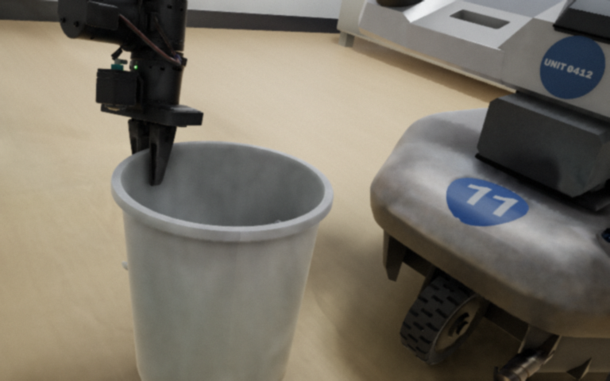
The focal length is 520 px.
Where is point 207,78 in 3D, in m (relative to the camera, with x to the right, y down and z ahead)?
(-0.359, -0.414, 1.924)

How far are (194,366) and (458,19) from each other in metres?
0.636

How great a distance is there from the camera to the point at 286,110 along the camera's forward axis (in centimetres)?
172.0

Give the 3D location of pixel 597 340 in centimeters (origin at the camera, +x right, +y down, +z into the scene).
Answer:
(35.3, 18.1, 62.9)

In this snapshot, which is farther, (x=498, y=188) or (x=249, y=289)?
(x=498, y=188)

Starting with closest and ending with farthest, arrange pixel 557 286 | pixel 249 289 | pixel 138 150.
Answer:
pixel 249 289 → pixel 557 286 → pixel 138 150

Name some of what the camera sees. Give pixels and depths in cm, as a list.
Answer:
- grey trash bin (210, 213): 67.1 cm

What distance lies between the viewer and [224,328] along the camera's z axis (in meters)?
0.508

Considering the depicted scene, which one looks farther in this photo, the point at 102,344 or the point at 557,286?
the point at 102,344

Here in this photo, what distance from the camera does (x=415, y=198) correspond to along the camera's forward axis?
0.665 metres

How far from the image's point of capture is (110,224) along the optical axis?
949 mm

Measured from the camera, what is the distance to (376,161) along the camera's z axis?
143.7 centimetres

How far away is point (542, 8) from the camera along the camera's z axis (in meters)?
2.021

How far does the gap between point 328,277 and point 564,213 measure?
16.10 inches

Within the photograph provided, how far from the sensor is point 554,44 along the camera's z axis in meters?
0.665

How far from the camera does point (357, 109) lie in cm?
186.8

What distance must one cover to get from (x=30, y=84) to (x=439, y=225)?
1.394 metres

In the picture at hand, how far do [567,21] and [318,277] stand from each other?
0.535 metres
